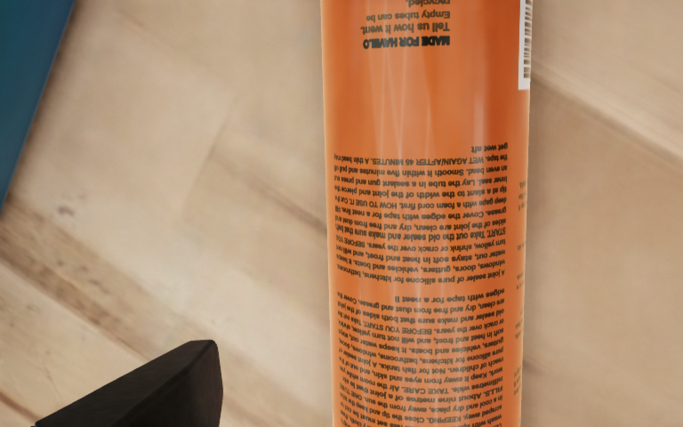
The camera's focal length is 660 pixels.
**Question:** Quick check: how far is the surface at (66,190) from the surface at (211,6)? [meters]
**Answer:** about 0.077 meters

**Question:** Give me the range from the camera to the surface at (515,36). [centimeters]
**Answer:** about 13.8 centimeters

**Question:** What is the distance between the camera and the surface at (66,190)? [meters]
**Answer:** about 0.215 meters

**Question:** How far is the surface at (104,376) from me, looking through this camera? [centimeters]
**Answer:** about 22.5 centimeters

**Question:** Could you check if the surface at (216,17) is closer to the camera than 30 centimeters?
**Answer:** yep

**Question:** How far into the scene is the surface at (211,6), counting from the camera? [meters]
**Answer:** about 0.191 meters

